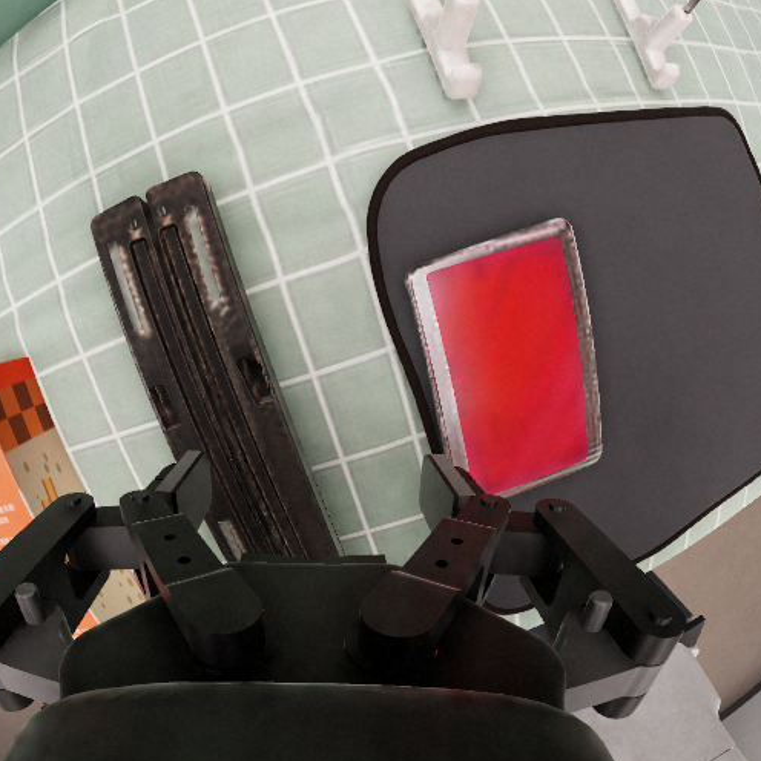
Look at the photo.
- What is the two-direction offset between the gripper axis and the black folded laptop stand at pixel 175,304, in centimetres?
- Shift 6.4 cm to the left and 6.2 cm up.
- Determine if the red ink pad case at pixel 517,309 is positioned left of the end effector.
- no
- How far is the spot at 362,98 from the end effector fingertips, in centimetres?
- Roughly 16.9 cm.
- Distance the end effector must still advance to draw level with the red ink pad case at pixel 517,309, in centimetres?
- About 3.6 cm.
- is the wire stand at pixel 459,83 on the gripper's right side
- yes
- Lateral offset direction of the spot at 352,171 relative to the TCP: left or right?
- Looks like right.
